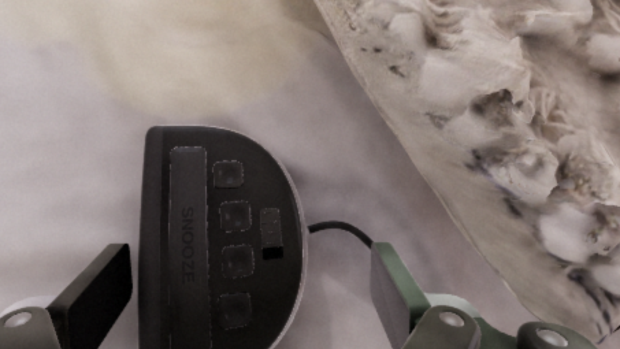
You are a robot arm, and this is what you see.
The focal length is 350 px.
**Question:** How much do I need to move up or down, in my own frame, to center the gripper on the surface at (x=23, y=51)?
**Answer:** Around 8.1 centimetres up, I think.

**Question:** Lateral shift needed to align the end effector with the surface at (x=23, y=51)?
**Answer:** Maybe 13.1 centimetres left.

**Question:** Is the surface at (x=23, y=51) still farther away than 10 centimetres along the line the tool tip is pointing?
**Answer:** No

